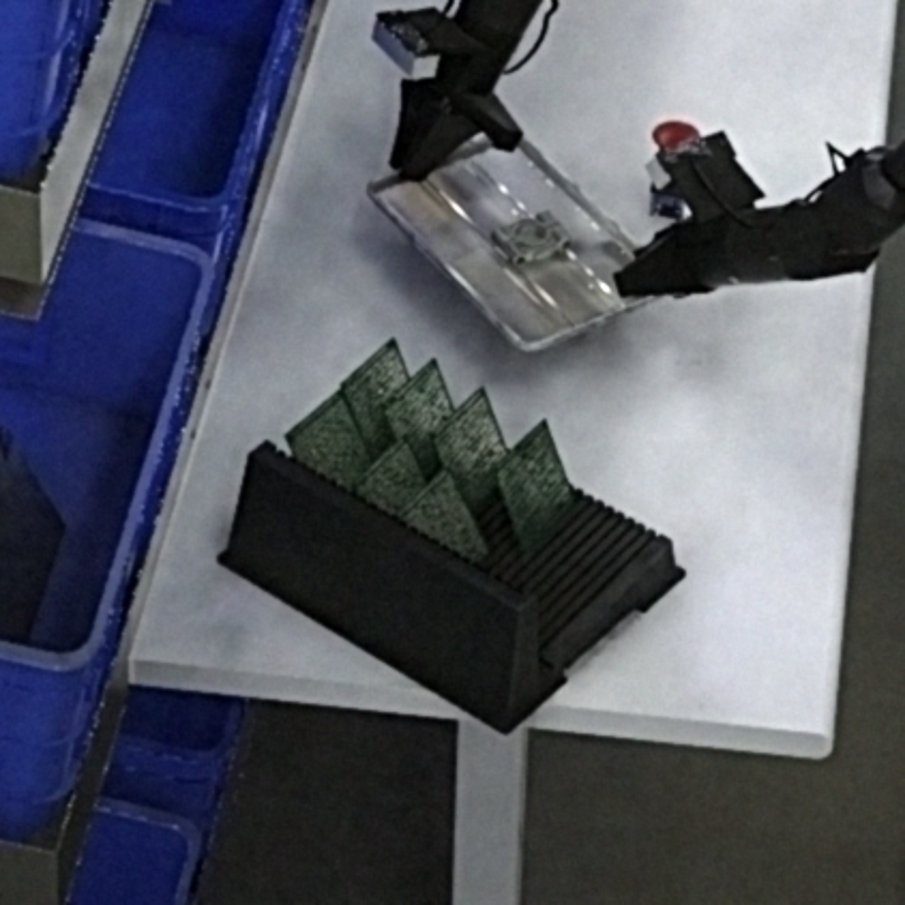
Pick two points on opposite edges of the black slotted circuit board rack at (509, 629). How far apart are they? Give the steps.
True size ≈ 27.6 cm
Edges: (262, 441), (597, 643)
Size in the image = √((597 − 262)² + (643 − 441)²) = 391 px
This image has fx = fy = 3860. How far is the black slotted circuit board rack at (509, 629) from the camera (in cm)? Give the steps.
Distance from the camera = focal length × true size / size in the image = 3860 × 27.6 / 391 = 272.5 cm
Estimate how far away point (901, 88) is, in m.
4.518
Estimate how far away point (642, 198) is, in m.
3.125
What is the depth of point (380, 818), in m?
3.552
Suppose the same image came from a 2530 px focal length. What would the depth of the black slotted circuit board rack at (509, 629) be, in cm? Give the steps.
Distance from the camera = focal length × true size / size in the image = 2530 × 27.6 / 391 = 178.6 cm
